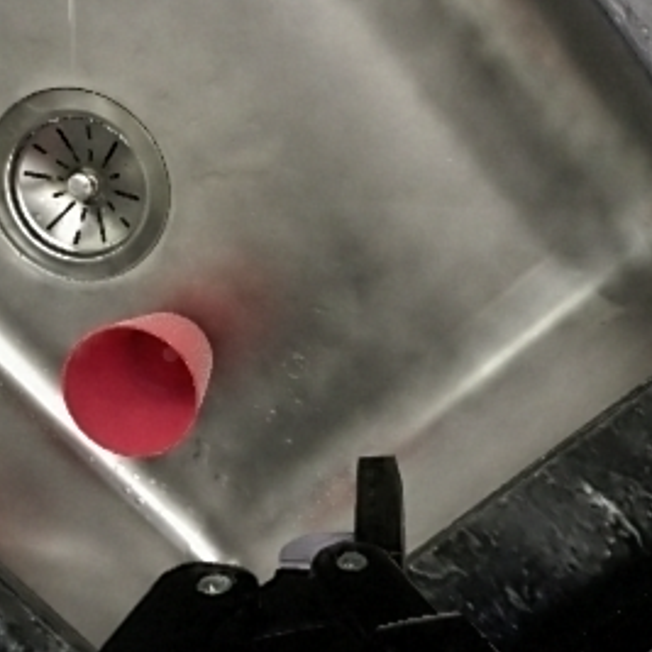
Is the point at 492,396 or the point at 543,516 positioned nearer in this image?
the point at 543,516

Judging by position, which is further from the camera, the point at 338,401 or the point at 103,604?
the point at 338,401

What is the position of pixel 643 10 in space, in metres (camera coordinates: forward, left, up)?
(0.358, -0.130, 0.127)

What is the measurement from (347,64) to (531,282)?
0.169m

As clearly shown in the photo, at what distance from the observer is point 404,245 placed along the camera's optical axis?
0.535 m

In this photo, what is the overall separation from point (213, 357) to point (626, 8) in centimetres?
32.1

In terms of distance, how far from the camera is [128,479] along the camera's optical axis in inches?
22.90

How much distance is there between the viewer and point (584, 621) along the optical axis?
0.397m

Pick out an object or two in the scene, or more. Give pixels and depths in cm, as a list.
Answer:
- red cup [106,377]: 53.6 cm
- sink strainer [67,174]: 56.8 cm

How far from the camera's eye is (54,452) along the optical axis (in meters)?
0.562

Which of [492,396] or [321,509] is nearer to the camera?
[492,396]

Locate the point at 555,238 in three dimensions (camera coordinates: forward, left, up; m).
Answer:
(0.525, -0.140, 0.053)

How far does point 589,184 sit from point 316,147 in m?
0.164

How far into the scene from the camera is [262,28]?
513mm

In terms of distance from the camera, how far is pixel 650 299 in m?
0.476

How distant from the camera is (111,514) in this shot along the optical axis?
0.563 m

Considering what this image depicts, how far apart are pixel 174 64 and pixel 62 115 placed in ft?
0.255

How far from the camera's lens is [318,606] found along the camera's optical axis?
0.117 metres
